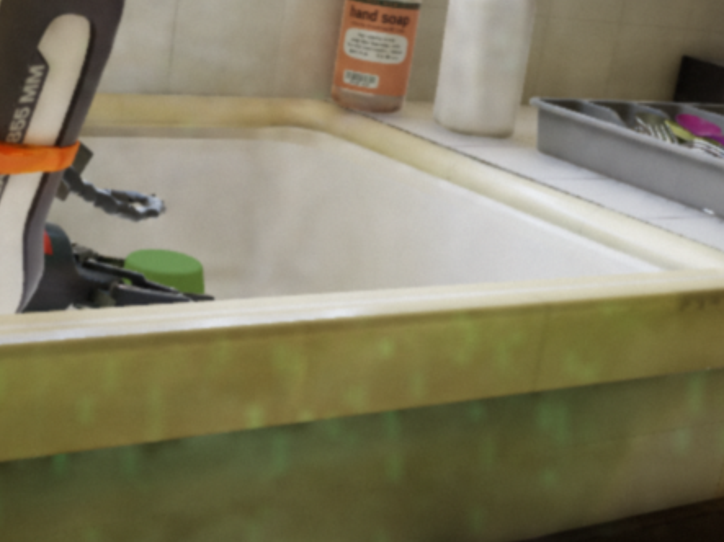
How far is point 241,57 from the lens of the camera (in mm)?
1232

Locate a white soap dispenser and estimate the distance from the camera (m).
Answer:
(491, 20), 1.186 m

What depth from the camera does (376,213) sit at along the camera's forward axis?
1.180 metres

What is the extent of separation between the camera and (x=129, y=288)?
91.7 cm

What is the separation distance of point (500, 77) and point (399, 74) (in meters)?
0.099

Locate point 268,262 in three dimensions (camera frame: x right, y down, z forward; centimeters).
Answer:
(-8.3, -0.8, 123.9)

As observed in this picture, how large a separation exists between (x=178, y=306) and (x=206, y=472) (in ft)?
0.256

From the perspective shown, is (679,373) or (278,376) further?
(679,373)

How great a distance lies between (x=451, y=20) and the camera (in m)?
1.215

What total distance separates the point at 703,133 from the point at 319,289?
0.353 metres

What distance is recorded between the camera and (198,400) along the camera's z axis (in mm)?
606

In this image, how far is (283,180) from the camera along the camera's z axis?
1249 mm

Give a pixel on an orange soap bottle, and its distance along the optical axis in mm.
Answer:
(376, 84), 1245 mm

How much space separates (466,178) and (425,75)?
0.276 metres

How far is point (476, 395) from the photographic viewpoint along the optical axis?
0.710 m

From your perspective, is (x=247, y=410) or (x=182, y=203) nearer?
(x=247, y=410)

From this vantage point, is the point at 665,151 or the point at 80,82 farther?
the point at 665,151

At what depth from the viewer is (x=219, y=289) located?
48.01 inches

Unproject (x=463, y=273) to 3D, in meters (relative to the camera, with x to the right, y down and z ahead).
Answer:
(0.079, 0.002, 1.092)
